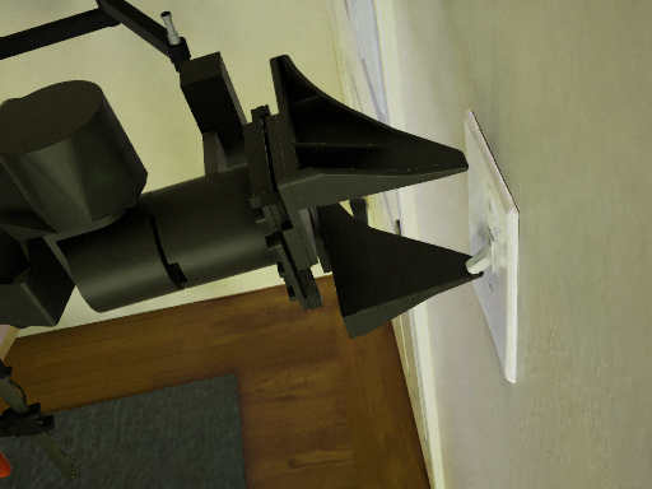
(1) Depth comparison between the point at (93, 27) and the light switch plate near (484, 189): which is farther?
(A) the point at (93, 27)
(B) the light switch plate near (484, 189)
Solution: (A)
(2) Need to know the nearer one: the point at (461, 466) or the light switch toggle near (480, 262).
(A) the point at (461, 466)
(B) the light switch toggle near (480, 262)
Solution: (B)
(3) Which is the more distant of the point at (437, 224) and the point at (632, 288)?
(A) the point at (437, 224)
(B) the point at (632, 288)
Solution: (A)
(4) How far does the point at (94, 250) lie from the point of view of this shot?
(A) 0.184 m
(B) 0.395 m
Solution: (B)
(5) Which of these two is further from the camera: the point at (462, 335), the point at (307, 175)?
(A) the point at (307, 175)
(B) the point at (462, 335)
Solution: (B)
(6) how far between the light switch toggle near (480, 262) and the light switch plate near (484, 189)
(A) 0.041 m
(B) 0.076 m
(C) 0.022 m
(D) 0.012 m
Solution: (A)
